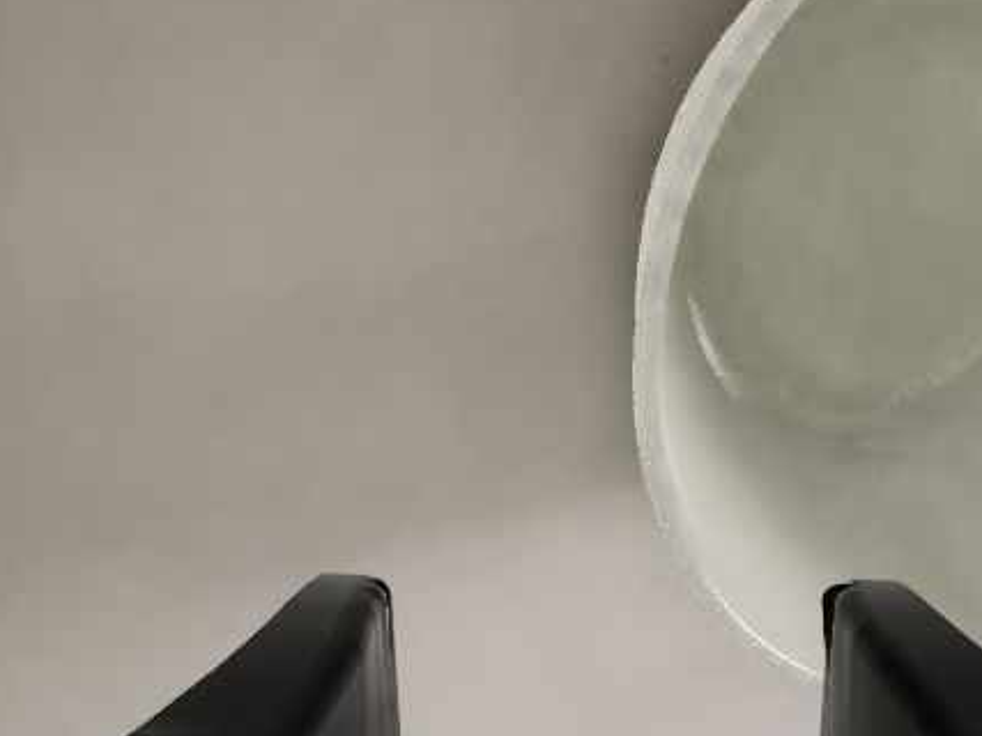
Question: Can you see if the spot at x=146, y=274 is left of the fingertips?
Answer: yes

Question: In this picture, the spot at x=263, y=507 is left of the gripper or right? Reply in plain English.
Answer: Hmm, left.

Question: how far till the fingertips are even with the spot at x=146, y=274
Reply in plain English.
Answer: It's 9.2cm.

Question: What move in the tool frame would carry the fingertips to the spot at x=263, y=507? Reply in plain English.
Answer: Move 5.3cm to the left, 3.2cm down and 9.8cm forward.

